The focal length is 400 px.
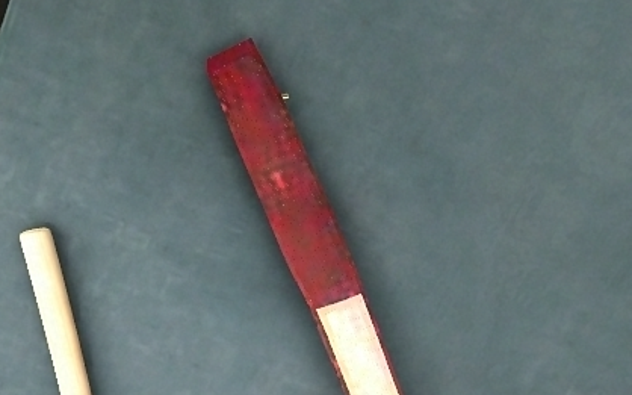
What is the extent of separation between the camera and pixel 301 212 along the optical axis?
20.5cm

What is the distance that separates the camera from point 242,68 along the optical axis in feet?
0.629

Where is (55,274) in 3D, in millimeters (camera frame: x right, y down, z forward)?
(-136, 40, 188)

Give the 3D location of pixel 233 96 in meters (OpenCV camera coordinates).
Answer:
(-0.042, -0.049, 0.193)

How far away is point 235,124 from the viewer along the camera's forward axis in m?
0.194

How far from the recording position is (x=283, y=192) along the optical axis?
0.665ft

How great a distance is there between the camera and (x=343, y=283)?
0.687 ft

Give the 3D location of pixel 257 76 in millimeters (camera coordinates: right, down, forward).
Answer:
(-30, -58, 193)

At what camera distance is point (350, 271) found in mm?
210

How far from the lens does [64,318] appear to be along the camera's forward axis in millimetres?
190

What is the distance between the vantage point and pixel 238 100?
19.3 cm

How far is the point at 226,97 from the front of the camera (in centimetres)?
19.2
